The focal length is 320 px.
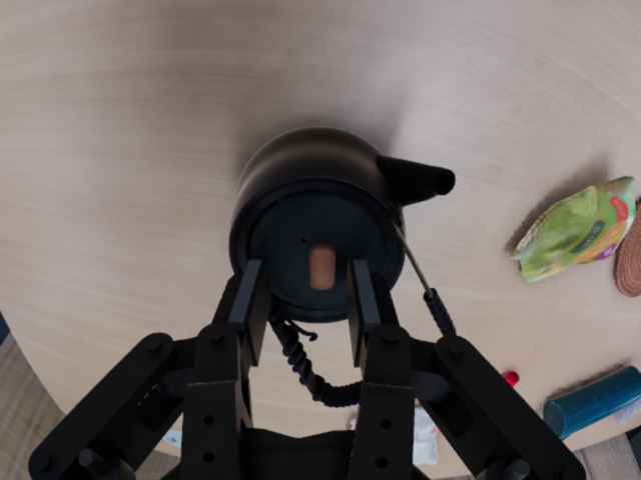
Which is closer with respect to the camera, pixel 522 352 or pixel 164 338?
pixel 164 338

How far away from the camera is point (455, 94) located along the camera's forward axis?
0.16 metres

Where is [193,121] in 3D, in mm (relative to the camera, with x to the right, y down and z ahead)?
(-76, -71, 174)

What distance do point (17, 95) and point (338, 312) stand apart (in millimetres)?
286

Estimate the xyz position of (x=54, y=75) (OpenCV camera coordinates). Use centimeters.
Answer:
(-18.6, -11.5, 15.0)

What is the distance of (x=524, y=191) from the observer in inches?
7.56

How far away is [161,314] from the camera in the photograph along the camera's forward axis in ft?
0.83

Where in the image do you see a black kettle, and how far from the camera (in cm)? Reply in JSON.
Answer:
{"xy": [286, 154], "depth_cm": 13.9}

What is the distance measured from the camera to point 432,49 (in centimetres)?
15.1

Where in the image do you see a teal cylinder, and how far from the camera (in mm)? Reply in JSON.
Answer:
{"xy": [566, 419], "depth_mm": 292}

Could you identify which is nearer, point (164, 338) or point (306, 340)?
point (164, 338)

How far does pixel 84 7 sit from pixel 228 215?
0.18 m

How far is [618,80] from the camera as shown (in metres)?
0.14

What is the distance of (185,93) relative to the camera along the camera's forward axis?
0.541 ft

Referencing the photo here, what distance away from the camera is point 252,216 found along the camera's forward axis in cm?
13.2

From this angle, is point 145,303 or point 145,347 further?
point 145,303

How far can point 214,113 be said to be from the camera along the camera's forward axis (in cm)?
17.2

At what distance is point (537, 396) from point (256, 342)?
0.43m

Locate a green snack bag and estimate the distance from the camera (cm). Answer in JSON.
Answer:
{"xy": [590, 218], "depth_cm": 16.7}

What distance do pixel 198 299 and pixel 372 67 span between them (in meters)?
0.21
